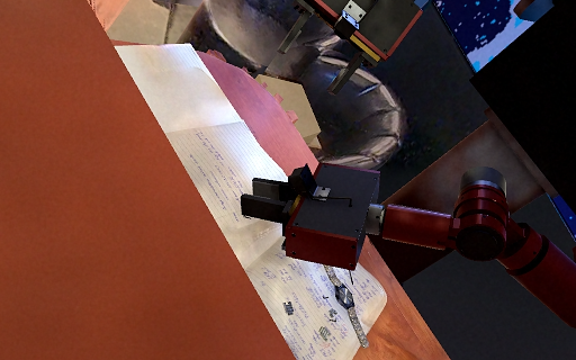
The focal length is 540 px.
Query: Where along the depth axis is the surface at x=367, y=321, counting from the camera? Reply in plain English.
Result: Close to 75.3 cm.
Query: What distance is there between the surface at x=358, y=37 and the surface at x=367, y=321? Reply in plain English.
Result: About 38.7 cm.
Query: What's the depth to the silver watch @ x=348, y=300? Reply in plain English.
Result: Its depth is about 73.9 cm.
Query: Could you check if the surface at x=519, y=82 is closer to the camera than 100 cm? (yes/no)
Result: yes
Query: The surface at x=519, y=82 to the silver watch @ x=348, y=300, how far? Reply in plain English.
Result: Approximately 42.4 cm.
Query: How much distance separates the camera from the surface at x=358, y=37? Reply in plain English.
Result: Its depth is about 71.1 cm.
